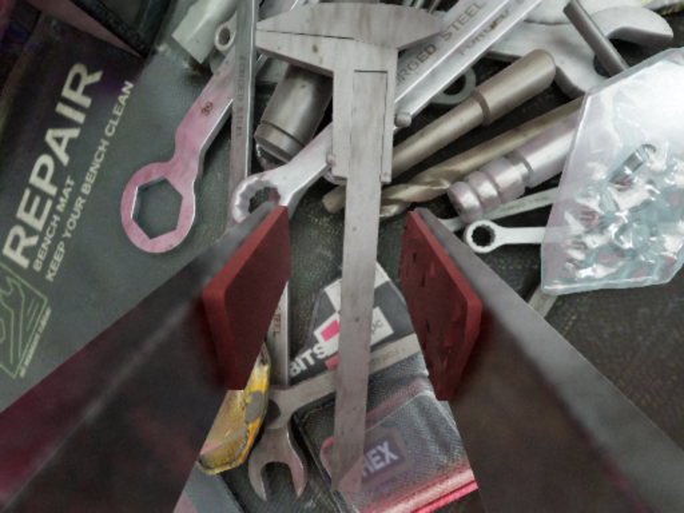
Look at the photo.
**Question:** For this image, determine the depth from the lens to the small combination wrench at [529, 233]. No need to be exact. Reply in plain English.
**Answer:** The small combination wrench at [529, 233] is at a depth of 12 centimeters.

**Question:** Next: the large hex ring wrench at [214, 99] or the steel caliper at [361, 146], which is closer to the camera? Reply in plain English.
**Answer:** When the large hex ring wrench at [214, 99] and the steel caliper at [361, 146] are compared by distance to the camera, the closer is the steel caliper.

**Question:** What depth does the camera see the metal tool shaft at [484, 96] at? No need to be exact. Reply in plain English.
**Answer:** The distance from the camera to the metal tool shaft at [484, 96] comes out to 12 centimeters.

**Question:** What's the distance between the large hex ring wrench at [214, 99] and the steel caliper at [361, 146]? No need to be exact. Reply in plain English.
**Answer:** The large hex ring wrench at [214, 99] and the steel caliper at [361, 146] sit about 10 centimeters from each other.

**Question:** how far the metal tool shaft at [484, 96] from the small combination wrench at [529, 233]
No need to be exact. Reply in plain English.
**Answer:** The distance of the metal tool shaft at [484, 96] from the small combination wrench at [529, 233] is about 7 centimeters.

